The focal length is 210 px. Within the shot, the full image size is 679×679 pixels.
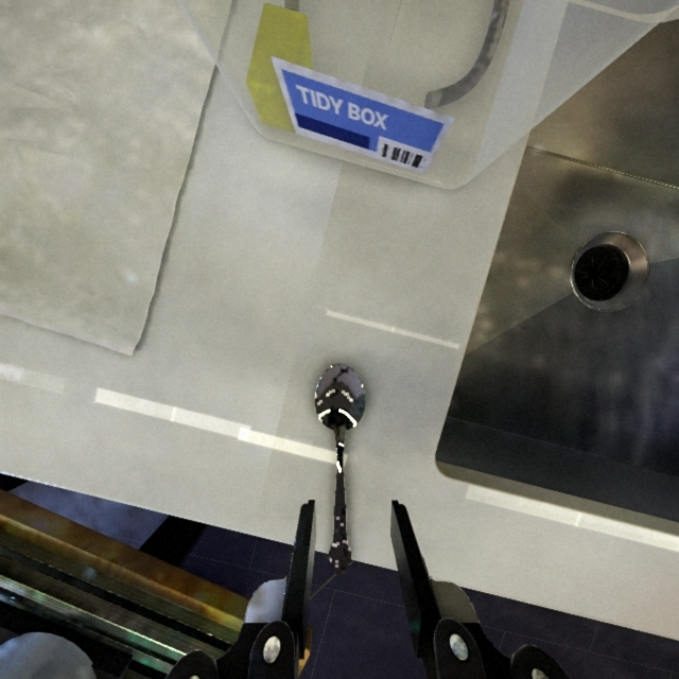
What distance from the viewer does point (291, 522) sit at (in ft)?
0.536

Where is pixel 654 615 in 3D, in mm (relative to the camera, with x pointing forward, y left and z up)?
(166, -250, -220)

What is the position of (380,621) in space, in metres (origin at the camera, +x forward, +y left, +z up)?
(1.102, -0.216, -1.486)

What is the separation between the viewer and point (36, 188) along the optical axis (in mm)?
147

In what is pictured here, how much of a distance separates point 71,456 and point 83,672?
34.2 cm

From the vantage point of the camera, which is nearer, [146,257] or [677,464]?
[146,257]

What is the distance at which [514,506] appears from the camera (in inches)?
6.36

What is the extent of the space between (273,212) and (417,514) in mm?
251

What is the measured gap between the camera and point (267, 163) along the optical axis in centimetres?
14.8

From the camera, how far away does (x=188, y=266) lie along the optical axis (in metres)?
0.152

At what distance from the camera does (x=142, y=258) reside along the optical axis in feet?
0.490

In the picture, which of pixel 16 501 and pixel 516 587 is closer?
pixel 516 587

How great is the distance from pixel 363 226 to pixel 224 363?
0.143m

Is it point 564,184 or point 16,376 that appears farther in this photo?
point 564,184

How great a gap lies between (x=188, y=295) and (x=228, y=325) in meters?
0.036

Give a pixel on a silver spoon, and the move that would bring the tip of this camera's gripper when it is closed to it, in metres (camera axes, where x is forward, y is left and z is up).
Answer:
(336, 411), offset (0.050, 0.009, 0.035)

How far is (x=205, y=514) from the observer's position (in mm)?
163

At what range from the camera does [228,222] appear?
0.494ft
